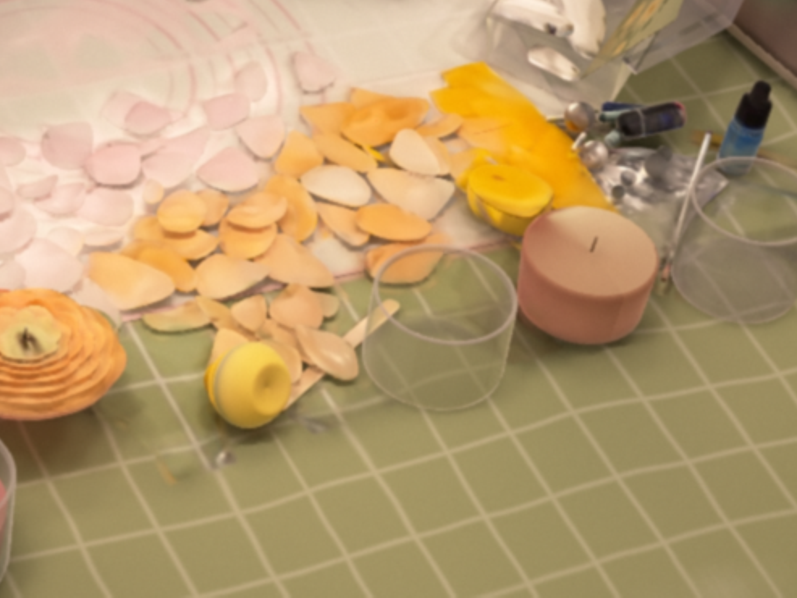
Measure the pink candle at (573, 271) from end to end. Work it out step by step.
Physical span: about 7.2 cm
Endpoints: (520, 253), (648, 296)
Apparent span = sqrt((648 - 520)^2 + (296 - 253)^2) = 135 px
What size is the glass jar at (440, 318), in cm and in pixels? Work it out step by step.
Physical span: about 9.1 cm
Endpoints: (423, 407), (455, 245)
Apparent span = sqrt((455 - 423)^2 + (407 - 245)^2) = 165 px
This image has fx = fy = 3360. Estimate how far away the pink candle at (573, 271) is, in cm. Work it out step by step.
Distance = focal length * physical span / apparent span = 3360 * 7.2 / 135 = 179.2 cm
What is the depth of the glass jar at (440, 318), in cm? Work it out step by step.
Distance = focal length * physical span / apparent span = 3360 * 9.1 / 165 = 185.3 cm
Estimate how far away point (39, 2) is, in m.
1.986
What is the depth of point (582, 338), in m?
1.818
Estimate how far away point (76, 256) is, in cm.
182.7
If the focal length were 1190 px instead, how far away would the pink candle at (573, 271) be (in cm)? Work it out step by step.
Distance = focal length * physical span / apparent span = 1190 * 7.2 / 135 = 63.5 cm
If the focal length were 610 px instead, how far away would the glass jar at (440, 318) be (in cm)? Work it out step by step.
Distance = focal length * physical span / apparent span = 610 * 9.1 / 165 = 33.6 cm
